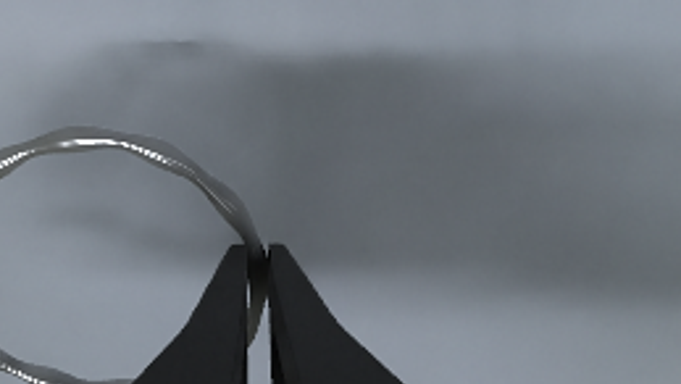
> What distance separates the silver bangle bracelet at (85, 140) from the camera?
0.089 m
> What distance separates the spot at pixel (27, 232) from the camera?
0.163 m
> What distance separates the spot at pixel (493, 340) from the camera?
0.222 m
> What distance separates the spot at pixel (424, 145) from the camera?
0.169 m
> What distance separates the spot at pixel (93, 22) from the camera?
0.130 m
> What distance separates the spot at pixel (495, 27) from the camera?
0.151 m
